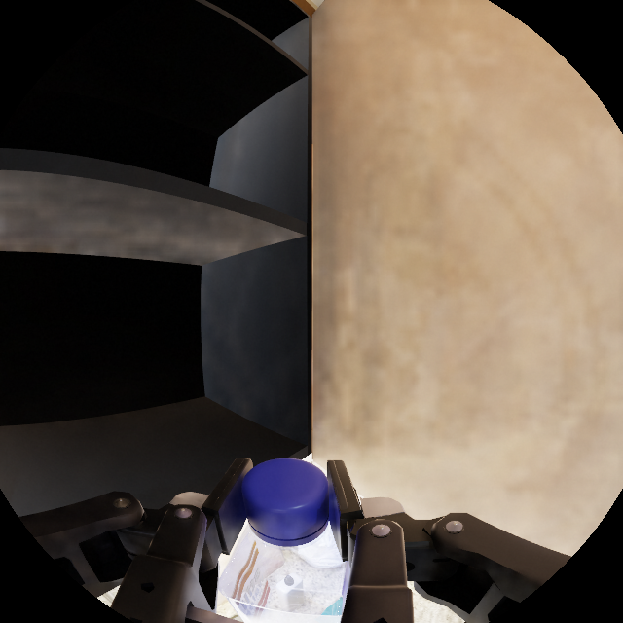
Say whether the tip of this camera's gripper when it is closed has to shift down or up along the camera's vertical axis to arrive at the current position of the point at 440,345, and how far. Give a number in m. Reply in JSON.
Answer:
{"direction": "up", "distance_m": 0.050}

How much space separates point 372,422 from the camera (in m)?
0.202

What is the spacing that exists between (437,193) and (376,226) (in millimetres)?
65

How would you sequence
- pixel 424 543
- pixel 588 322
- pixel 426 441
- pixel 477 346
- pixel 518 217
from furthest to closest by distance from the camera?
pixel 426 441, pixel 477 346, pixel 518 217, pixel 588 322, pixel 424 543

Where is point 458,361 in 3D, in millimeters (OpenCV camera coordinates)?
(93, 32, 135)

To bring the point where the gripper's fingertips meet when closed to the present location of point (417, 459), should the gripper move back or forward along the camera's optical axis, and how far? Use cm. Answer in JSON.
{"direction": "forward", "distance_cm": 6.9}

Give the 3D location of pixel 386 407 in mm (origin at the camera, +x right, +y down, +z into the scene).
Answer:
(63, 80, 188)

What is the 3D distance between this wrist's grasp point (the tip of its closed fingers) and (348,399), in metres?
0.153

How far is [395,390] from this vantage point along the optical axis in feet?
0.593

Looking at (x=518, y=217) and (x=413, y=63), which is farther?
(x=413, y=63)

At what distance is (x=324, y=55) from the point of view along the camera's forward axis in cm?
25.5

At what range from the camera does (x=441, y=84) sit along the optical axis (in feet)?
0.384

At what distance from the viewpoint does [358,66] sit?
19.4 centimetres

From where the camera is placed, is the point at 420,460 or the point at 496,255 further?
the point at 420,460

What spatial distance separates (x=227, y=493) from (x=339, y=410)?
0.655ft

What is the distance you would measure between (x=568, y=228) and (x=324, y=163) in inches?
10.50

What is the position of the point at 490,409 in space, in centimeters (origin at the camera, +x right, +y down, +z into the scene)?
(10.7, 5.8, 11.2)

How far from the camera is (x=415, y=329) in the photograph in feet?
0.548

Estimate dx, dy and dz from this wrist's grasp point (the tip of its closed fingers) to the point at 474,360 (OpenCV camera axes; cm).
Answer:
(10.8, -4.3, 3.9)

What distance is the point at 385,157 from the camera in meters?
0.182

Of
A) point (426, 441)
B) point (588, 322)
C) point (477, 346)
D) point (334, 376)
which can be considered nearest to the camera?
point (588, 322)

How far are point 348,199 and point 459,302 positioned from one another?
0.508ft

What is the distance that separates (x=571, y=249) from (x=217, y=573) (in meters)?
0.193

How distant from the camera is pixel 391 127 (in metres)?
0.171

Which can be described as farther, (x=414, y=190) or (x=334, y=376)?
(x=334, y=376)

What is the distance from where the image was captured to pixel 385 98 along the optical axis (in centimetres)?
17.0

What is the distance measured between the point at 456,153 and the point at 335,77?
257 mm
